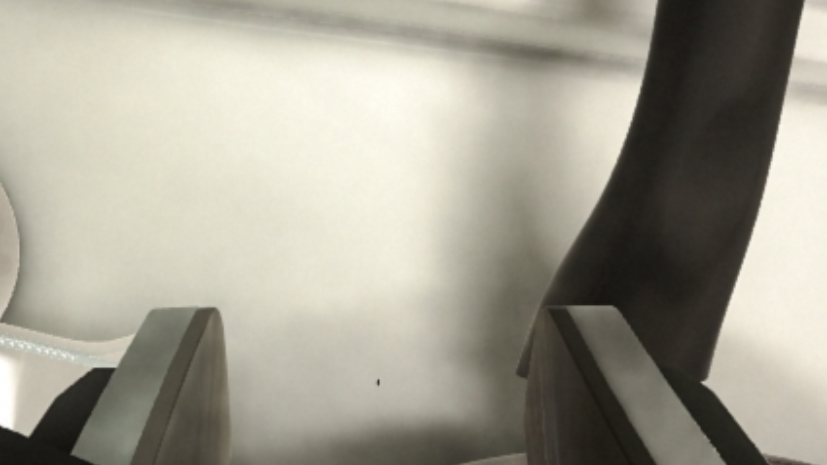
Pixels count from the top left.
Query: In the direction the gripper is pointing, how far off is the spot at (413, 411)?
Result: Around 10.4cm to go.
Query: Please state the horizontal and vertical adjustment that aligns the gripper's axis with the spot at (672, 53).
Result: The sideways and vertical offset from the gripper's axis to the spot at (672, 53) is 5.2cm to the right and 2.5cm up.
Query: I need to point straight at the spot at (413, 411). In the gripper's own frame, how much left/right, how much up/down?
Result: The in-plane displacement from the gripper axis to the spot at (413, 411) amounts to 1.3cm to the right and 8.1cm down.
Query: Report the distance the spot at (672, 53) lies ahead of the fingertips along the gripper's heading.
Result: I'd say 6.2cm.
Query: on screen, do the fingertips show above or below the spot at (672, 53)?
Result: In the picture, the fingertips are below the spot at (672, 53).
